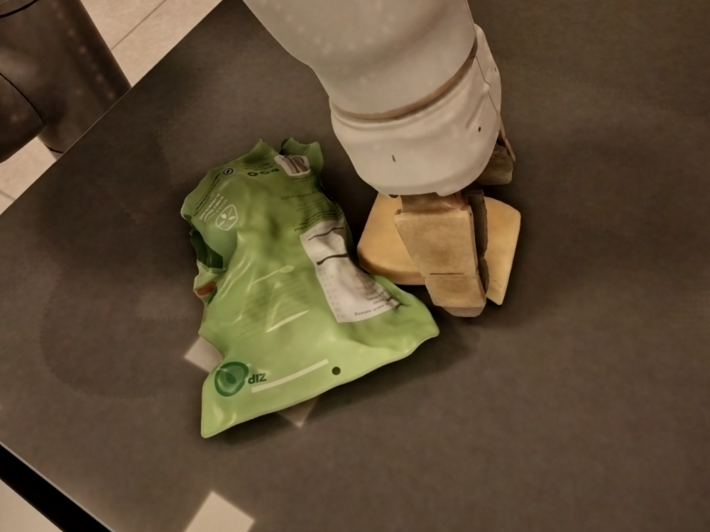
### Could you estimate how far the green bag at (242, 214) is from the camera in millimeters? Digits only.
396

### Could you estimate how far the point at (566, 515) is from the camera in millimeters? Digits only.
341

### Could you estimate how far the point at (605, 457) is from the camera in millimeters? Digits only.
354

